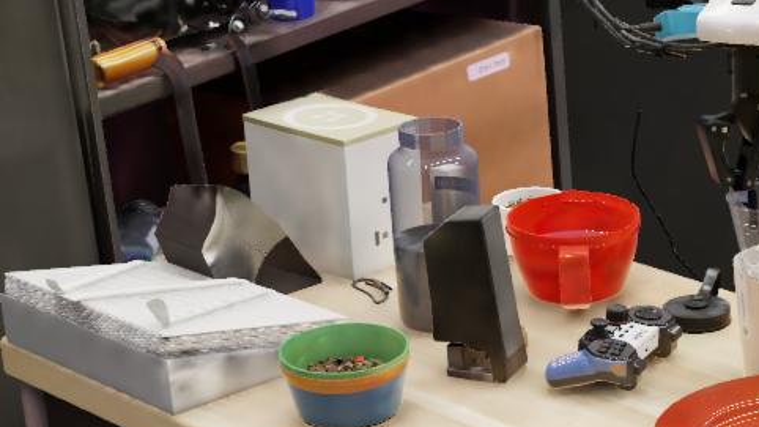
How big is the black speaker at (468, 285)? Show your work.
True size ≈ 16.5 cm
Edges: (455, 213), (487, 382)
Size in the image = √((487 − 455)² + (382 − 213)²) = 172 px
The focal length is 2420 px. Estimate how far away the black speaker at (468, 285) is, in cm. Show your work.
Distance = focal length × true size / size in the image = 2420 × 16.5 / 172 = 232.2 cm
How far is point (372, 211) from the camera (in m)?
2.572
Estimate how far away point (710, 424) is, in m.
2.178
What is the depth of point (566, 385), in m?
2.276
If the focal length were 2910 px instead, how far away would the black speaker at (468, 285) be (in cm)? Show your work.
Distance = focal length × true size / size in the image = 2910 × 16.5 / 172 = 279.2 cm
